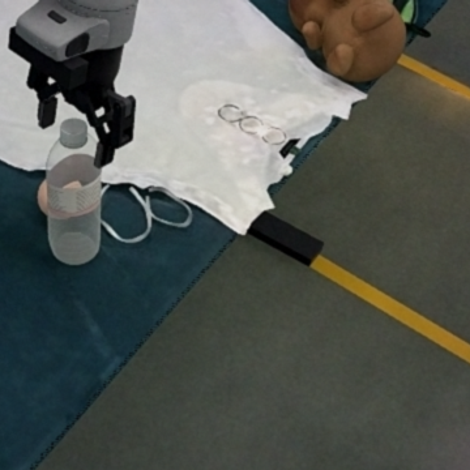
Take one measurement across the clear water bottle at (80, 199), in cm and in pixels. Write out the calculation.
Physical size ~ 6.6 cm
Opposite edges: (47, 199), (100, 199)
Size in pixels = 100 - 47 = 53 px
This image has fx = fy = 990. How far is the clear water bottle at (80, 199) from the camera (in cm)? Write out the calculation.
Depth = focal length * physical size / size in pixels = 990 * 6.6 / 53 = 123.3 cm
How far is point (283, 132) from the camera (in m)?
1.509
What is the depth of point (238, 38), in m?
1.637
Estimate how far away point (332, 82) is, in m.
1.597
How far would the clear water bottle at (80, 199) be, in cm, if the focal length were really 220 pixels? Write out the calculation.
Depth = focal length * physical size / size in pixels = 220 * 6.6 / 53 = 27.4 cm
